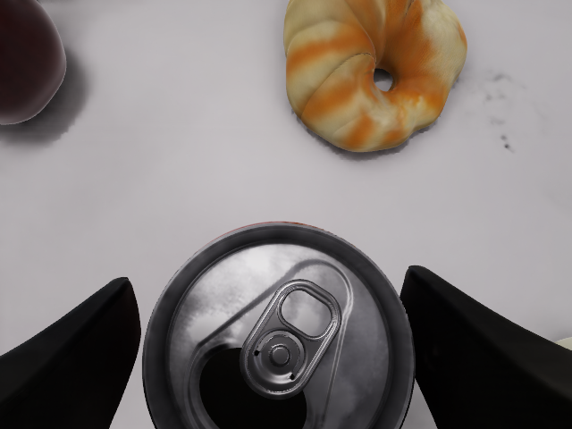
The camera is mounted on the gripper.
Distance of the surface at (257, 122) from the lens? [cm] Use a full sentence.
The distance between the lens and the surface at (257, 122) is 24.0 cm.

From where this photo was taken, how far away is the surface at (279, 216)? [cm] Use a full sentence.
The depth of the surface at (279, 216) is 23.2 cm.

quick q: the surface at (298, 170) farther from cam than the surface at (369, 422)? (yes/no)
yes

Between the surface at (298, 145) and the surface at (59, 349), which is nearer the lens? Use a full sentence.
Between the surface at (59, 349) and the surface at (298, 145), the one closer to the camera is the surface at (59, 349).

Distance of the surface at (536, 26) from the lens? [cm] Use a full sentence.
The camera's distance to the surface at (536, 26) comes out to 25.8 cm.

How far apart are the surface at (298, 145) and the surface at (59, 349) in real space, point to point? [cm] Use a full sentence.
The actual distance between the surface at (298, 145) and the surface at (59, 349) is close to 18.1 cm.

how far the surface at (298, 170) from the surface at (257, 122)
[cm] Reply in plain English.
Straight-line distance, the surface at (298, 170) to the surface at (257, 122): 3.8 cm.

